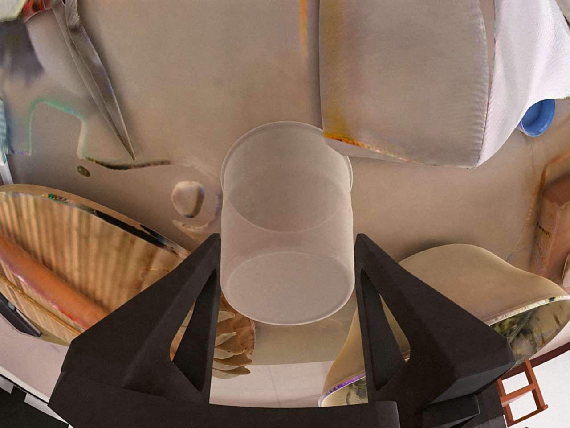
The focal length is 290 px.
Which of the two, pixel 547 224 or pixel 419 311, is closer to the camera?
pixel 419 311

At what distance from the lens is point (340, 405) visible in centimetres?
20.2

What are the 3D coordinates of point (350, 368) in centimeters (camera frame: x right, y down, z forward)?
(3.6, 8.4, 13.6)

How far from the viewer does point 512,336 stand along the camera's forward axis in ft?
0.59

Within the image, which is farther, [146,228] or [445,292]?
[146,228]

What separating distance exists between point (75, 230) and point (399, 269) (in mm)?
186

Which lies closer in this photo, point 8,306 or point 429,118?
point 429,118

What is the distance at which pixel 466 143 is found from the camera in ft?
0.31

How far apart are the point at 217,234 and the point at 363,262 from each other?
0.06m

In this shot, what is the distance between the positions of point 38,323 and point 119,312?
40.4cm

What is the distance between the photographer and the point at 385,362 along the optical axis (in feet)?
0.30

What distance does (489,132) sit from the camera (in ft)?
0.28

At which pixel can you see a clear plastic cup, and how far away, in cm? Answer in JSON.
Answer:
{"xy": [261, 232], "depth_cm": 9.1}

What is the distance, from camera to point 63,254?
0.17 meters

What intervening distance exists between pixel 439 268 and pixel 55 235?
257mm

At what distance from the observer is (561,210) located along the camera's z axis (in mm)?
138

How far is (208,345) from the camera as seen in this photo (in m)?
0.10

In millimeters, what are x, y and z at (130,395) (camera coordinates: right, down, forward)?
(-29, 34, 40)
